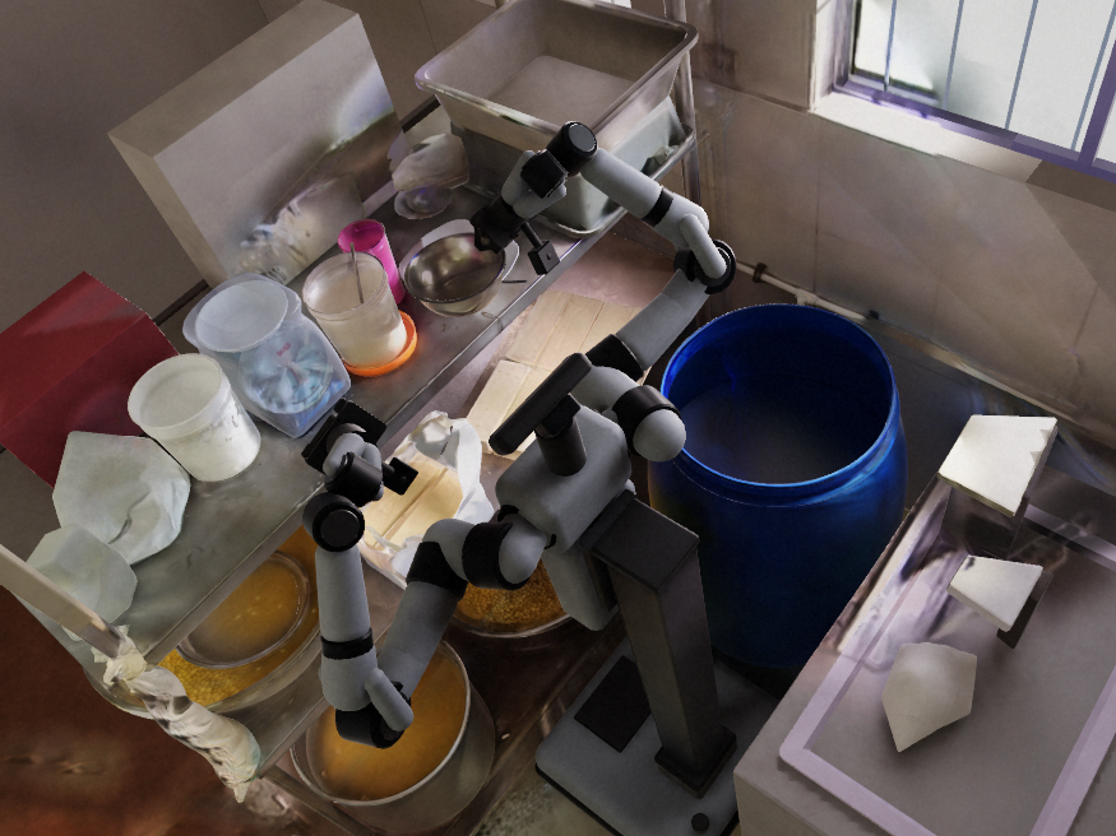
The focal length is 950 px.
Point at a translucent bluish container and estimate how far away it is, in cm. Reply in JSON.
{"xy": [288, 398], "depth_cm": 152.8}
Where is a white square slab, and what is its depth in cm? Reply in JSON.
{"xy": [1017, 449], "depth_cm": 160.9}
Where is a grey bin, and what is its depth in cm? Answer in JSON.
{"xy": [545, 60], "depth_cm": 189.8}
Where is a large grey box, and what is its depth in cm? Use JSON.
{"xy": [306, 147], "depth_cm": 169.7}
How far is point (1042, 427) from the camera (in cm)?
162.7
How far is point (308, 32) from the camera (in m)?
1.64
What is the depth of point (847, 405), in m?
2.24
